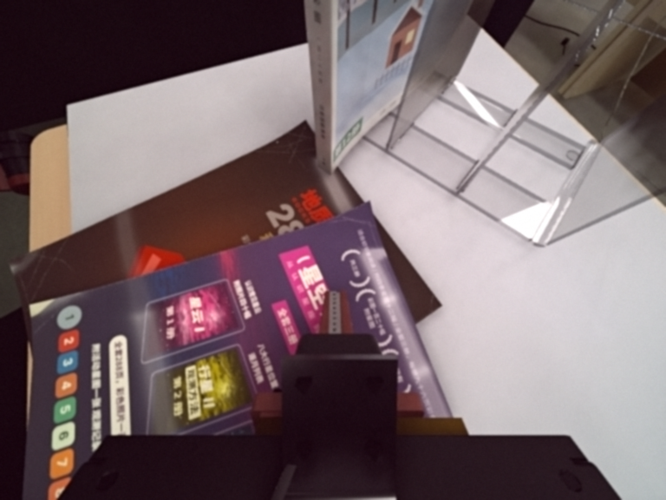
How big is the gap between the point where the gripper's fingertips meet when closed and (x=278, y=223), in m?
0.090

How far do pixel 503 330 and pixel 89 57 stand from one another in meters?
1.421

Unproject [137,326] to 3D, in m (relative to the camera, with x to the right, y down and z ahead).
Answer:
(-0.138, 0.054, 0.169)

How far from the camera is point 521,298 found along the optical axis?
190 millimetres

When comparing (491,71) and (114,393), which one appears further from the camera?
(491,71)

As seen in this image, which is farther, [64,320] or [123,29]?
[123,29]

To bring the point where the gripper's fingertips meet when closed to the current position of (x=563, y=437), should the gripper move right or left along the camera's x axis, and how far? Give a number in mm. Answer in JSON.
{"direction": "right", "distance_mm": 66}

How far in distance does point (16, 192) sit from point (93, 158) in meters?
0.364

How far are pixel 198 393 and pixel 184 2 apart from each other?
1.232m

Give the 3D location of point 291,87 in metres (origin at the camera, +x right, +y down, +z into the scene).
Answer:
(-0.047, -0.184, 0.271)

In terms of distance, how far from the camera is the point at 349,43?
0.449 feet

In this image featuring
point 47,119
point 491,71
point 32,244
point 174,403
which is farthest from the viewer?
point 47,119

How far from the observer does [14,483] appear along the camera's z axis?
44.4 cm

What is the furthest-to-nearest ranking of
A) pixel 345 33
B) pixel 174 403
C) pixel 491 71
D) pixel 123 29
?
1. pixel 123 29
2. pixel 491 71
3. pixel 174 403
4. pixel 345 33

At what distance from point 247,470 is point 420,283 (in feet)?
0.518

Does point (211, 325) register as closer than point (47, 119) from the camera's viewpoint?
Yes

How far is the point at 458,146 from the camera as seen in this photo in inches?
9.55

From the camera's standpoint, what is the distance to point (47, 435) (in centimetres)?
14.8

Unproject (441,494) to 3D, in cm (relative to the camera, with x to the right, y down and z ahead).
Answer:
(2.7, 6.1, 5.9)

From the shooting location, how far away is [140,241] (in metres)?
0.198

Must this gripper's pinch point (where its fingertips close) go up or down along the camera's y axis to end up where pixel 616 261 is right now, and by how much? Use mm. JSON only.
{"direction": "up", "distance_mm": 24}

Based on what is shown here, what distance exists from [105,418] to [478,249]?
0.962 feet

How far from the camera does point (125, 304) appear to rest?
0.571ft

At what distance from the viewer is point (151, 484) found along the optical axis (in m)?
0.061

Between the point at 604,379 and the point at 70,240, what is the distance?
16.67 inches

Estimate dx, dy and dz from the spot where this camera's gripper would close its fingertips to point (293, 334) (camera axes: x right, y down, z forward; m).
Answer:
(-0.029, 0.025, 0.014)

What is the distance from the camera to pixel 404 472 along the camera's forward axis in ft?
0.207
